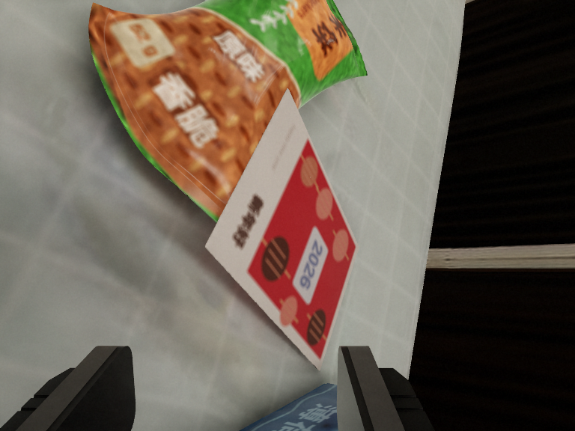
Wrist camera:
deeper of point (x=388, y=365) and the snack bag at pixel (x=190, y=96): Point (x=388, y=365).
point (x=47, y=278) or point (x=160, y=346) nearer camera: Point (x=47, y=278).
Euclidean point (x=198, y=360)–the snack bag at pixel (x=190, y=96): 12.1 cm.
